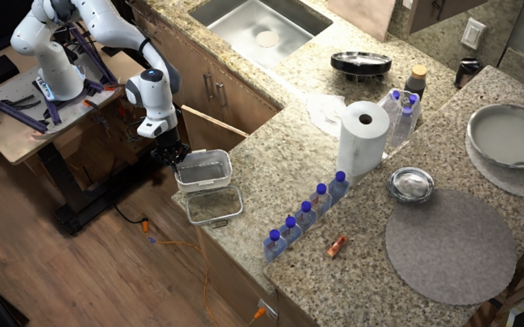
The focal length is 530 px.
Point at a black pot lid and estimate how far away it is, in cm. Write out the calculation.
Pixel: (344, 63)
Edges: (330, 63), (388, 70)
Size in the image = sqrt((388 - 330)^2 + (70 - 63)^2) = 58 px
Physical size ≈ 22.4 cm
Depth = focal length * physical size / size in the image = 530 * 22.4 / 58 = 204.7 cm
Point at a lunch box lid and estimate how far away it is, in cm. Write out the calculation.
Pixel: (200, 210)
Edges: (186, 213), (242, 203)
Size in the image = sqrt((242 - 186)^2 + (213 - 203)^2) = 57 px
Physical size ≈ 18.9 cm
Depth = focal length * physical size / size in the image = 530 * 18.9 / 57 = 175.7 cm
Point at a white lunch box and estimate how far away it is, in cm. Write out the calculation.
Pixel: (209, 171)
Edges: (174, 174), (231, 165)
Size in the image = sqrt((231 - 174)^2 + (174 - 165)^2) = 58 px
Physical size ≈ 19.0 cm
Depth = focal length * physical size / size in the image = 530 * 19.0 / 58 = 173.6 cm
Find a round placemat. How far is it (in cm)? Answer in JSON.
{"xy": [424, 244], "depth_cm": 157.4}
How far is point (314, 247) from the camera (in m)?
1.58
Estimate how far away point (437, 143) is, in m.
1.79
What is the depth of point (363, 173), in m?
1.76
